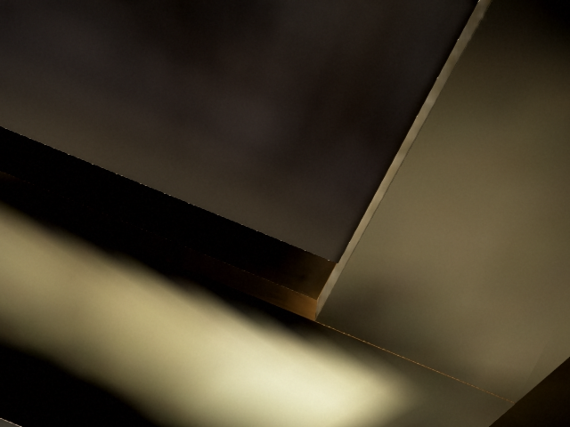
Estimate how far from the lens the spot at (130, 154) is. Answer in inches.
about 24.5 inches
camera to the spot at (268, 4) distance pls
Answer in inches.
about 18.8 inches
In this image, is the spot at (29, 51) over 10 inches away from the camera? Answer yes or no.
yes
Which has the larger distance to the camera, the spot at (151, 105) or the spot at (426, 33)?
the spot at (151, 105)
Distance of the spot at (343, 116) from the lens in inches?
about 20.6 inches
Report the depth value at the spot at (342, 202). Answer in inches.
about 23.1 inches
